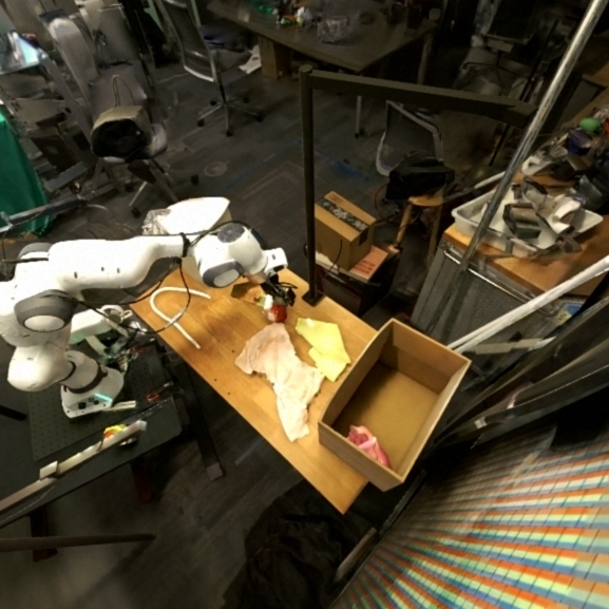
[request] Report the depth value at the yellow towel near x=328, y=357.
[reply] About 1.32 m
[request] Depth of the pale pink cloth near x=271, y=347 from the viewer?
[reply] About 1.32 m
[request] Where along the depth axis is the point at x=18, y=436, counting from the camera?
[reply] About 1.29 m
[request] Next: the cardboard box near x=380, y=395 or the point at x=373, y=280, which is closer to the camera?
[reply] The cardboard box near x=380, y=395
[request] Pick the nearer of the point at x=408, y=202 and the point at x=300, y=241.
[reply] The point at x=408, y=202
